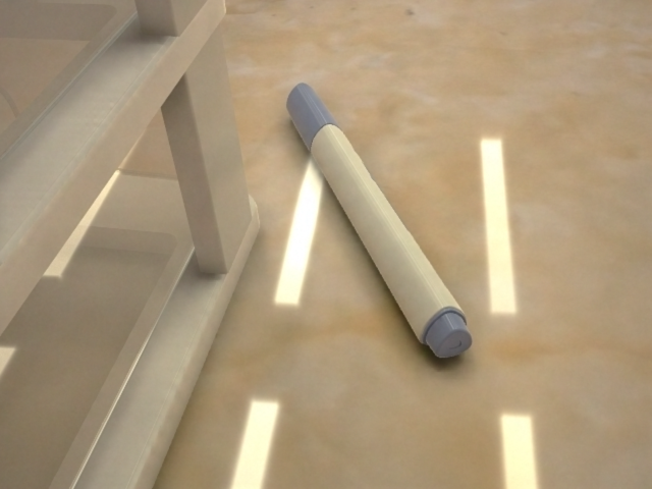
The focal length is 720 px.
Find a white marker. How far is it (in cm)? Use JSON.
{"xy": [444, 329], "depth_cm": 16.8}
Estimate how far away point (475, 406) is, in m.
0.164
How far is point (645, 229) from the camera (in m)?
0.206
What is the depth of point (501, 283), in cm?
19.3
